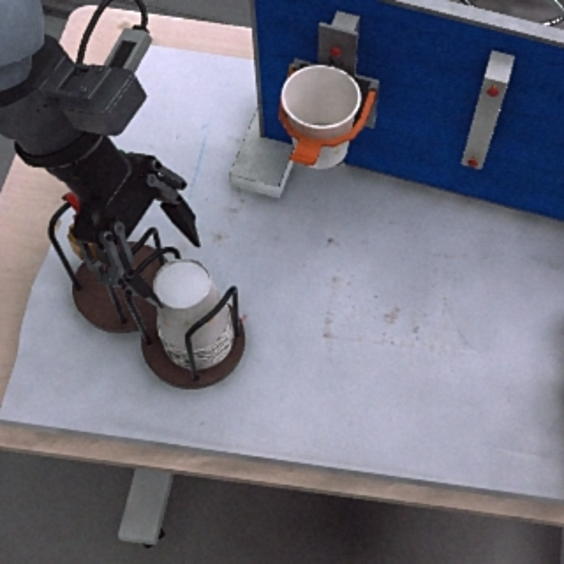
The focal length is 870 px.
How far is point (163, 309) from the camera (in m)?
0.813
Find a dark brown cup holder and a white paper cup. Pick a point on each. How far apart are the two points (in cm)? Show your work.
Dark brown cup holder: pixel (97, 305), depth: about 93.0 cm
White paper cup: pixel (332, 99), depth: about 85.4 cm
Difference across the image: about 32.5 cm
Depth difference = 93.0 - 85.4 = 7.6 cm
Straight-line distance = sqrt(difference across the image^2 + depth difference^2) = sqrt(32.5^2 + 7.6^2) = 33.4 cm
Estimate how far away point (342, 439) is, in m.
0.893
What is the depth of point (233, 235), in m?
0.995
